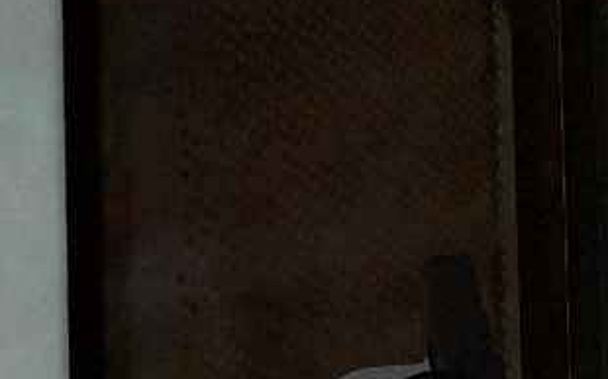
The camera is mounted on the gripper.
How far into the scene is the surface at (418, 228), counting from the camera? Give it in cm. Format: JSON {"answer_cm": 22.0}
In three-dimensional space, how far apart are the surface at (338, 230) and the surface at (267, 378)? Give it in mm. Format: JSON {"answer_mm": 28}
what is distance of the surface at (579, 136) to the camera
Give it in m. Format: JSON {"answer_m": 0.188}
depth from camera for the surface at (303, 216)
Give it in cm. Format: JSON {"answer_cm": 19.7}
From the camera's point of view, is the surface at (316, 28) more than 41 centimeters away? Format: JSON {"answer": false}
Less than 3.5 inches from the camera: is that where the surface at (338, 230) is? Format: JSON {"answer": false}
